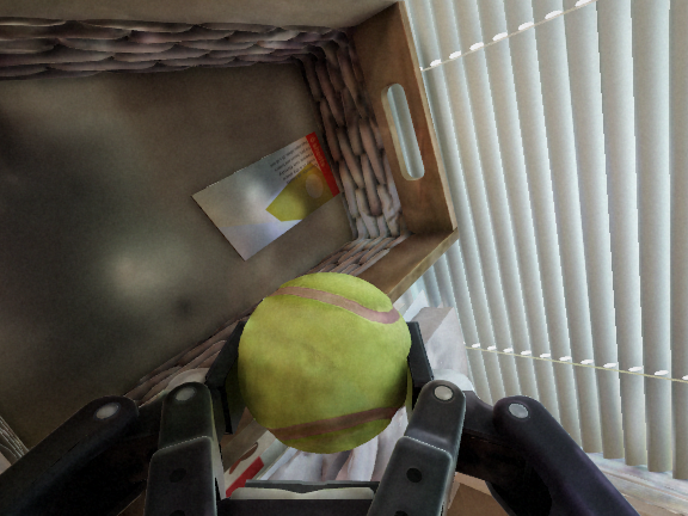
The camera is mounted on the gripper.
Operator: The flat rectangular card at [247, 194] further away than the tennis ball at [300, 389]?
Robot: Yes.
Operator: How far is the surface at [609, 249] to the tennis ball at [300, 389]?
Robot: 31.7 cm.
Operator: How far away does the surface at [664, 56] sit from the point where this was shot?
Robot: 22.9 cm.
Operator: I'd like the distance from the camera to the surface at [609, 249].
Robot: 29.8 cm.
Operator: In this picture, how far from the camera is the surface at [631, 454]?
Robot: 35.8 cm.
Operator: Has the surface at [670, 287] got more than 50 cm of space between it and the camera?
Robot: No.
